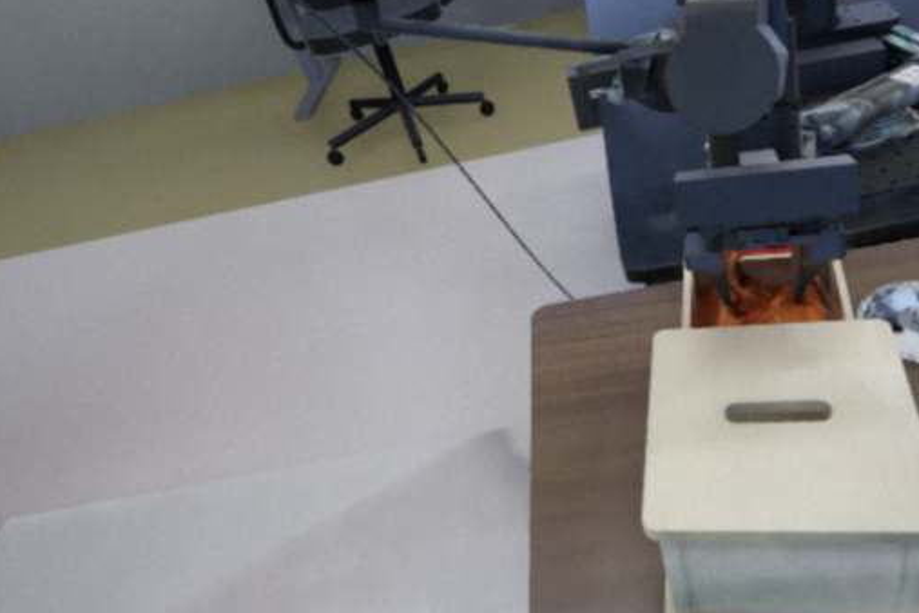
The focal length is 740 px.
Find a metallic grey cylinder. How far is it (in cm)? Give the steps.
Position in the image: (860, 107)
Edges: (858, 87), (886, 145)
Size in pixels = √((886 - 858)² + (145 - 87)²) = 64 px
True size ≈ 7.1 cm
Depth = focal length · true size / size in pixels = 740 · 7.1 / 64 = 82.1 cm
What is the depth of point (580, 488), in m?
0.538
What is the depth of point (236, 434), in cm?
170.9
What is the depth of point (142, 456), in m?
1.715
